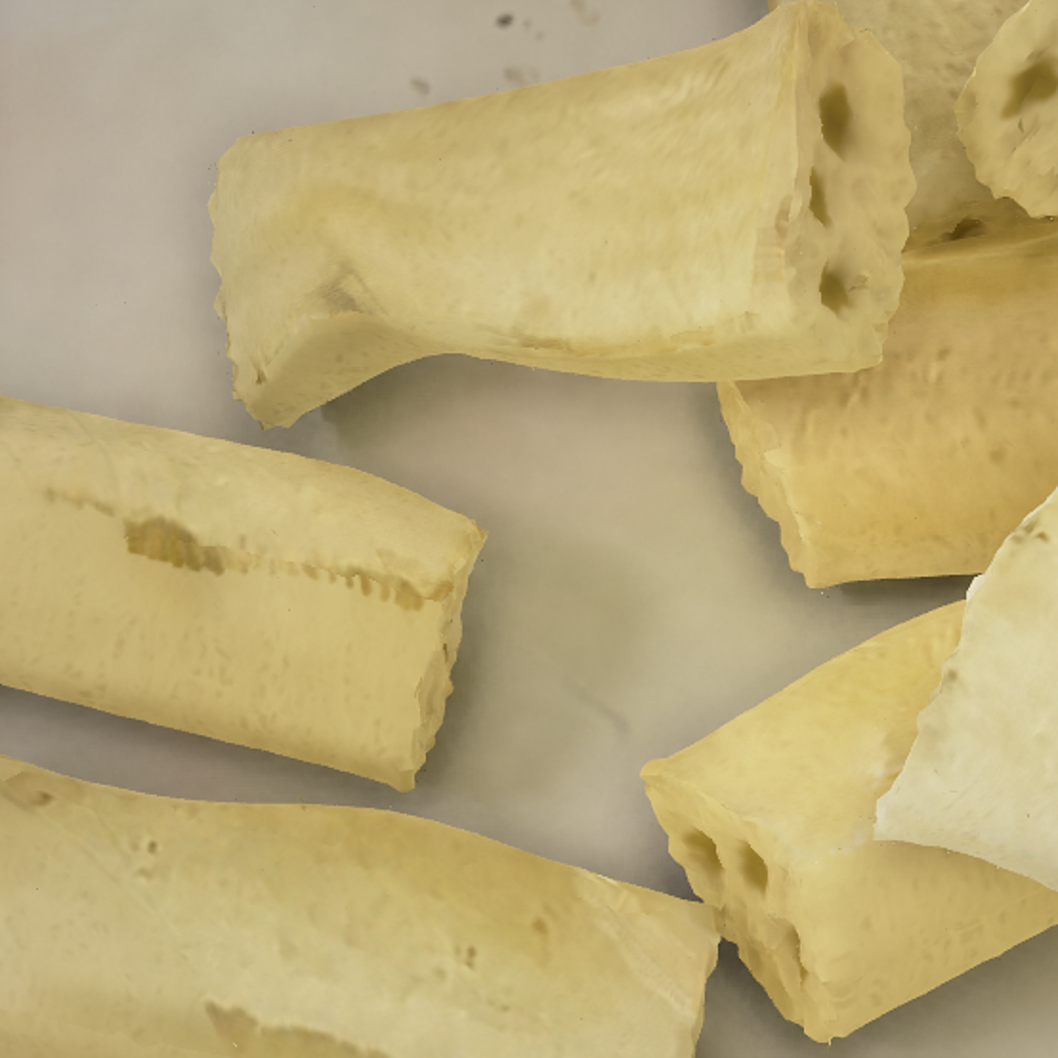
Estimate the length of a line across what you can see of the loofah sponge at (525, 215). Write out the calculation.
Real size ≈ 14.2 cm
Opposite edges: (212, 247), (914, 177)
Apparent size = √((914 - 212)² + (247 - 177)²) = 705 px
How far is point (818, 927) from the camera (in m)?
0.740
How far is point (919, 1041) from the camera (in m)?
0.790
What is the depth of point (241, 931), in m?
0.736
